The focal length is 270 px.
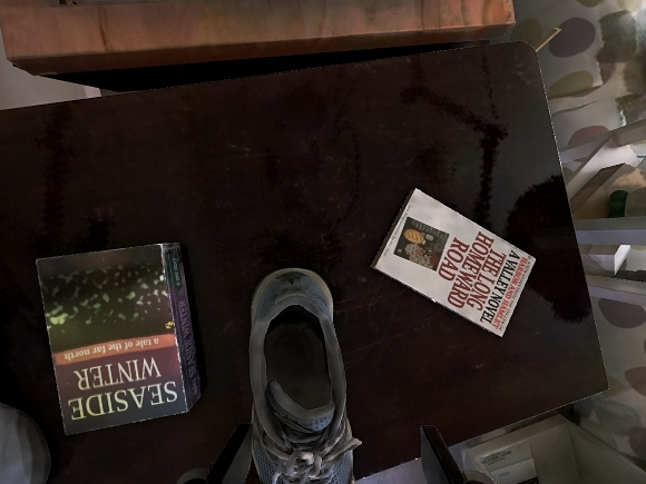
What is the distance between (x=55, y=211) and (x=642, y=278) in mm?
858

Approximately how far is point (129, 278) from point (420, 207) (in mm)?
311

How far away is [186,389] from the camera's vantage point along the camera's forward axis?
0.897 ft

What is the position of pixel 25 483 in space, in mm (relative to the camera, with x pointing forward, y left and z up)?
(260, 268, -220)

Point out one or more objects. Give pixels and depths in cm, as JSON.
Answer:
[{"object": "printed papers", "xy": [521, 451], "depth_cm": 102.5}, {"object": "book", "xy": [140, 346], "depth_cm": 26.9}, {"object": "grey shoe", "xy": [294, 407], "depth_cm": 20.0}]

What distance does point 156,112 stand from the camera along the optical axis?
304 millimetres

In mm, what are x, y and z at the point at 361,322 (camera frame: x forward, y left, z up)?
(316, -48, -96)

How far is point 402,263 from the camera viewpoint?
0.991 feet

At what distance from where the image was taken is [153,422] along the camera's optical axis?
0.971 feet

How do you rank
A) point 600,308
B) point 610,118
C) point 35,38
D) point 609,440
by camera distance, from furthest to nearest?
point 609,440, point 600,308, point 610,118, point 35,38

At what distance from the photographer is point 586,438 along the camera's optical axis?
3.179 feet

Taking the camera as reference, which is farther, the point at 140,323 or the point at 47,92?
the point at 47,92

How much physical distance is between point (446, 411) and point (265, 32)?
1.669ft

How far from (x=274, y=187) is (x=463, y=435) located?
0.382m

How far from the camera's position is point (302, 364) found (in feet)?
0.905

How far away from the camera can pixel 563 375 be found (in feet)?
1.097

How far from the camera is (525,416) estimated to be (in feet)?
1.079

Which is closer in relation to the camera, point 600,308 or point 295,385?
point 295,385
